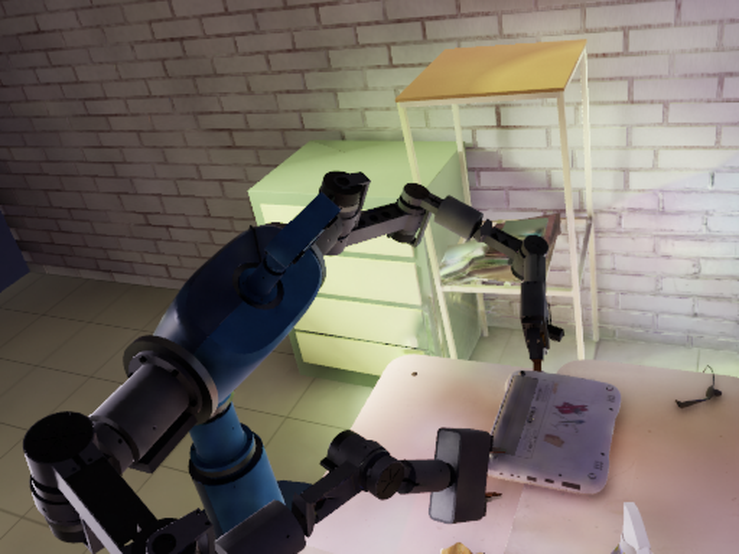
the grey laptop battery seen at (517, 417) distance to camera ... 49.3 inches.
the white laptop seen at (541, 458) depth ... 46.0 inches.
the spot at (531, 459) depth (from camera) ... 46.0 inches.
further back: the spot at (311, 517) or the spot at (477, 244) ... The spot at (477, 244).
more remote of the spot at (451, 434) and the spot at (412, 374) ... The spot at (412, 374).
deeper of the spot at (557, 224) and the spot at (231, 359) ... The spot at (557, 224).
measured distance the white laptop seen at (541, 458) to the grey laptop battery seen at (517, 417) ... 4.0 inches.
true distance the spot at (531, 459) to the spot at (311, 517) ... 17.4 inches.
